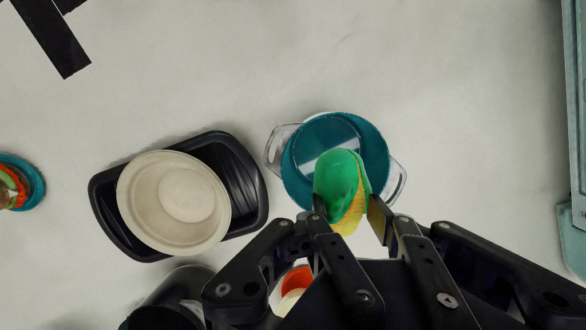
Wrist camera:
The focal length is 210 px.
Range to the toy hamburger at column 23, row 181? 31 cm
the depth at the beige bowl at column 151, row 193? 31 cm
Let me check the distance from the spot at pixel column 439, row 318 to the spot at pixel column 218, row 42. 31 cm
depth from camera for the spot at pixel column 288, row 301 35 cm
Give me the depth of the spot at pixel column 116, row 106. 29 cm
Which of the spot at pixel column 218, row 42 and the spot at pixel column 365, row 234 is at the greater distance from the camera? The spot at pixel column 365, row 234
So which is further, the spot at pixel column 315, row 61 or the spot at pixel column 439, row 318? The spot at pixel column 315, row 61
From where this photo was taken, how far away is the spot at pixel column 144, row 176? 29 cm
